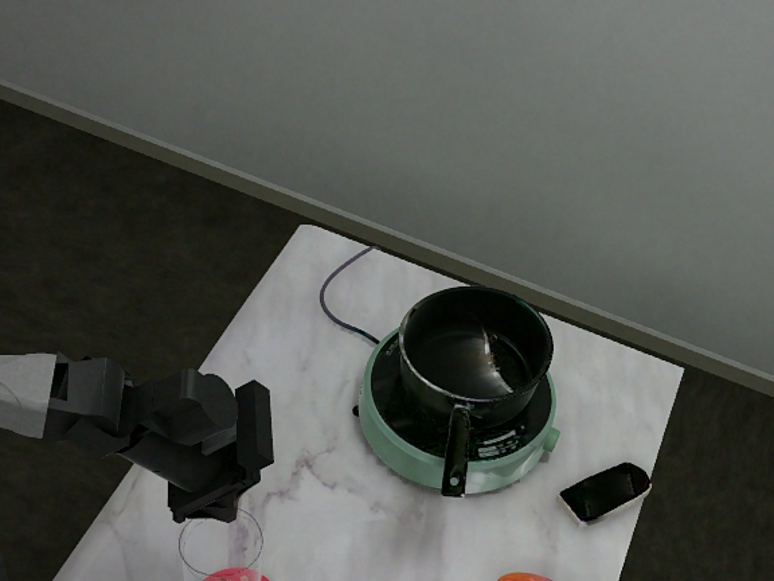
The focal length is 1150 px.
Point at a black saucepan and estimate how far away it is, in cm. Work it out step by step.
Location: (434, 382)
Edges: (398, 339), (513, 418)
Span in the image = sqrt((513 - 398)^2 + (418 - 339)^2) = 140 px
Actual span ≈ 18.6 cm
Depth = focal length * actual span / span in the image = 1150 * 18.6 / 140 = 152.8 cm
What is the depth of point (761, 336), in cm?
261.3
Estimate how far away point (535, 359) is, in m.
1.584
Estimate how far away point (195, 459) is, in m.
1.154
